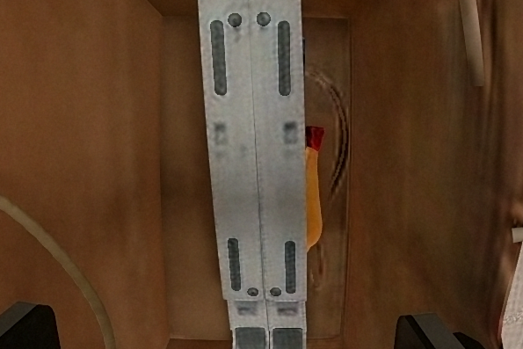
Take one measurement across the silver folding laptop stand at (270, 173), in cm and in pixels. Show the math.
Actual size ≈ 6.1 cm
Opposite edges: (210, 175), (305, 172)
Apparent size = √((305 - 210)² + (175 - 172)²) = 95 px
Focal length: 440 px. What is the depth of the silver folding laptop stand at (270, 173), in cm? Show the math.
Depth = focal length · actual size / apparent size = 440 · 6.1 / 95 = 28.3 cm
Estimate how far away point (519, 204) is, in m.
0.085
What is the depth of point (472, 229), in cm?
10.8
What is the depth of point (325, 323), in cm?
35.0
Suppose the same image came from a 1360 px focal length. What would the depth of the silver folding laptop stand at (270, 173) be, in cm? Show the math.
Depth = focal length · actual size / apparent size = 1360 · 6.1 / 95 = 87.3 cm
